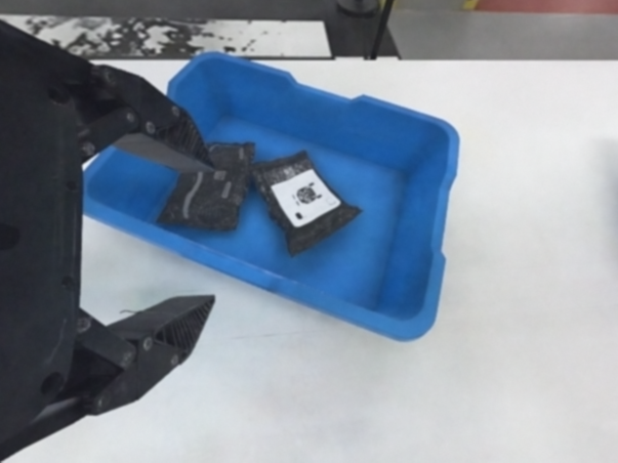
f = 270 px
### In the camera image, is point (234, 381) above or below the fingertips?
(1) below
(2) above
(1) below

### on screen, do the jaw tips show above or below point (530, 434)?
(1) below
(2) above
(2) above

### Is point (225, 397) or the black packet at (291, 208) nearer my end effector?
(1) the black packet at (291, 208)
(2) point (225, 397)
(1) the black packet at (291, 208)

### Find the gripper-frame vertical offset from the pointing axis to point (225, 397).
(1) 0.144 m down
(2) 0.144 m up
(1) 0.144 m down

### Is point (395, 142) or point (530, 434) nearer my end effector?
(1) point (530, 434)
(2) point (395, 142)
(2) point (395, 142)

